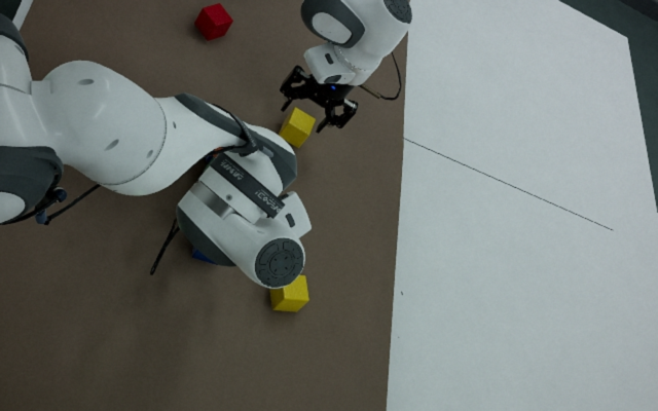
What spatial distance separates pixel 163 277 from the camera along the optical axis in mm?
1429

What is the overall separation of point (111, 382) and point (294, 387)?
1.009ft

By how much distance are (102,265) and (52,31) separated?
476mm

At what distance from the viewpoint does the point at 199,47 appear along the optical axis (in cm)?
173.6

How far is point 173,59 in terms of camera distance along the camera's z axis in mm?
1685

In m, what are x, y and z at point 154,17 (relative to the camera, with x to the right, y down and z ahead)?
(-0.345, -0.371, 1.717)

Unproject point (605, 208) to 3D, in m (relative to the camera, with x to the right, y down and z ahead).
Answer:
(0.677, 0.006, 2.129)

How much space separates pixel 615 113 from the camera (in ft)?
7.79

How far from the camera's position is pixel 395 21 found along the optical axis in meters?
1.43

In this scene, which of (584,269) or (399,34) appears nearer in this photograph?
(399,34)

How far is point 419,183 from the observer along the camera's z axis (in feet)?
6.07

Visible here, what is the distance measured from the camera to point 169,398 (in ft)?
4.35

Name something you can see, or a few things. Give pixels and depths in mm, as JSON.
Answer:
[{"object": "yellow block", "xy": [291, 129], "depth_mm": 1692}]

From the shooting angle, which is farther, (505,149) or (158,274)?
(505,149)

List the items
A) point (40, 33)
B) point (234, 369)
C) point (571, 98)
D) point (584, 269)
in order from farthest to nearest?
1. point (571, 98)
2. point (584, 269)
3. point (40, 33)
4. point (234, 369)

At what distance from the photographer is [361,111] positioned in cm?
187.3

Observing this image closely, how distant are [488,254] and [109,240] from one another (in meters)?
0.82

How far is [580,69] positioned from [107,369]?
1631mm
